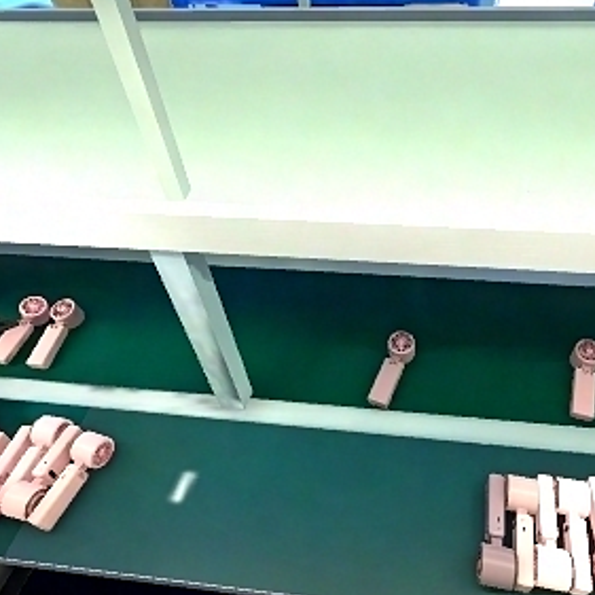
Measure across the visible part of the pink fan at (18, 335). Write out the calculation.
Real size ≈ 18.3 cm
Opposite edges: (0, 364), (42, 298)
Apparent size = √((42 - 0)² + (364 - 298)²) = 78 px
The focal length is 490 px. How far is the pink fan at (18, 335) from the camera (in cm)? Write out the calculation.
Depth = focal length × real size / apparent size = 490 × 18.3 / 78 = 115.0 cm
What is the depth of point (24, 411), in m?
1.072
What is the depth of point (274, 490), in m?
0.931
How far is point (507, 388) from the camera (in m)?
1.082
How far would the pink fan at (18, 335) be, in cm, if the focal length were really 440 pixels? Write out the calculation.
Depth = focal length × real size / apparent size = 440 × 18.3 / 78 = 103.2 cm
